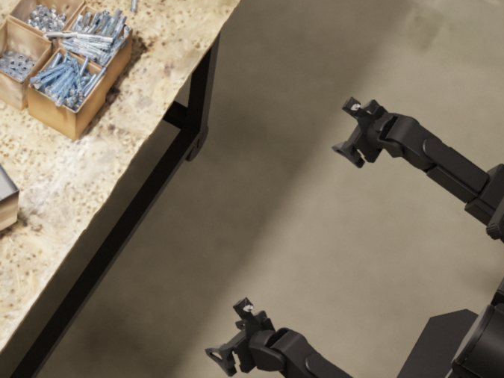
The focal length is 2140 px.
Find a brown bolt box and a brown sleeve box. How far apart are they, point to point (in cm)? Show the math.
Brown bolt box: pixel (49, 113), depth: about 420.7 cm
Brown sleeve box: pixel (117, 57), depth: about 424.5 cm
Gap in the image plane: about 17.3 cm
Depth gap = 424.5 - 420.7 = 3.8 cm
Distance = sqrt(gap in the image plane^2 + depth gap^2) = sqrt(17.3^2 + 3.8^2) = 17.7 cm
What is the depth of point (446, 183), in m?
4.30
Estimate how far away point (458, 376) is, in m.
3.83
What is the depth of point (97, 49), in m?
4.21
